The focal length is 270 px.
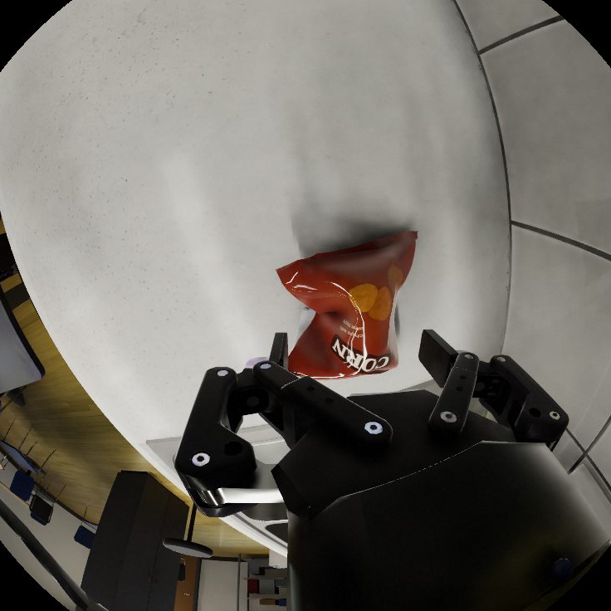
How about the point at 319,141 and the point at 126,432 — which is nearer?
the point at 319,141

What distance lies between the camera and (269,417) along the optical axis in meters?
0.112

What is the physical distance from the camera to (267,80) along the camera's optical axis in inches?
6.74

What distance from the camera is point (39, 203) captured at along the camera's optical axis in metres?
0.185

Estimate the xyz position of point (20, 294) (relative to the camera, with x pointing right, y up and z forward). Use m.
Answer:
(-1.545, 0.062, 0.842)

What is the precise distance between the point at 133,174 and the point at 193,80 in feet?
0.344

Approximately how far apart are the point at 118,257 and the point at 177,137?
13.5cm

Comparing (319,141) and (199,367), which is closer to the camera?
(319,141)

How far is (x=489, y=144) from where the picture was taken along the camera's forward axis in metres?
0.199

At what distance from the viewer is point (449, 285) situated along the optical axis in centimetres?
26.7

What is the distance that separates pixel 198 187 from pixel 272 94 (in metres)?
0.106

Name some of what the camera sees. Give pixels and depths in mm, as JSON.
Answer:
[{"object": "red chip bag", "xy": [342, 311], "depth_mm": 224}]

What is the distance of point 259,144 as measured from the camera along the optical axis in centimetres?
19.7

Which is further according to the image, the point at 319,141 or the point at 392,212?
the point at 392,212

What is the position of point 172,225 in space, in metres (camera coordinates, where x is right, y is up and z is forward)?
(-0.125, 0.075, 0.221)

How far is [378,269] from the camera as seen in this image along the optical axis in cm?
19.9

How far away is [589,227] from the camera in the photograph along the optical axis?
0.125 meters

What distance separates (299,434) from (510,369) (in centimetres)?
10.1
